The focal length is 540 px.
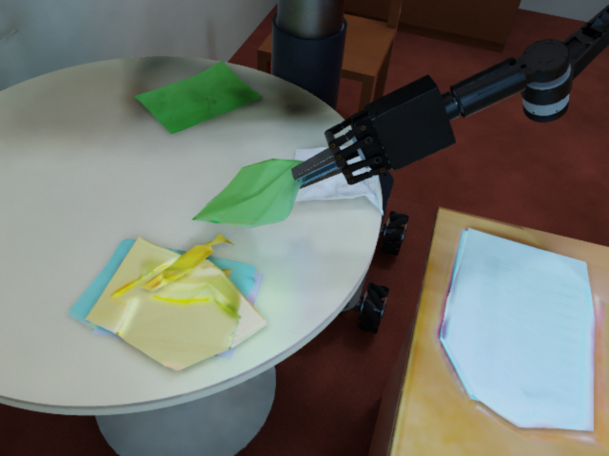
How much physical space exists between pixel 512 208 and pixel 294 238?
4.637 ft

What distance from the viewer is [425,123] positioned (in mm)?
706

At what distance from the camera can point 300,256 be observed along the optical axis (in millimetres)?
821

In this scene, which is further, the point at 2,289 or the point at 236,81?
the point at 236,81

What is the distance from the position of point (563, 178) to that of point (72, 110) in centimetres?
185.7

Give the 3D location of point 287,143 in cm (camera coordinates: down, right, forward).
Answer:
(-15.7, -3.1, 100.5)

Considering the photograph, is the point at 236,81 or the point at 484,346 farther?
the point at 236,81

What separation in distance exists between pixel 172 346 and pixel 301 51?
2.185 feet

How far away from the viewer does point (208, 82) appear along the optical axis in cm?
112.4

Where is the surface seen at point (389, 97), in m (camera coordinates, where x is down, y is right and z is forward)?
(-0.172, 0.112, 0.708)

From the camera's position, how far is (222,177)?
93.1 centimetres

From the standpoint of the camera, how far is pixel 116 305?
72.7 cm

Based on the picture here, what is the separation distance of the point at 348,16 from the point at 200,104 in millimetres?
1128

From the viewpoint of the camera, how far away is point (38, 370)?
0.668 metres

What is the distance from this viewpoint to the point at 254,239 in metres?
0.837

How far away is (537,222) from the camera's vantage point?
196.7 cm

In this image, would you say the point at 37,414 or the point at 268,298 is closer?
the point at 268,298
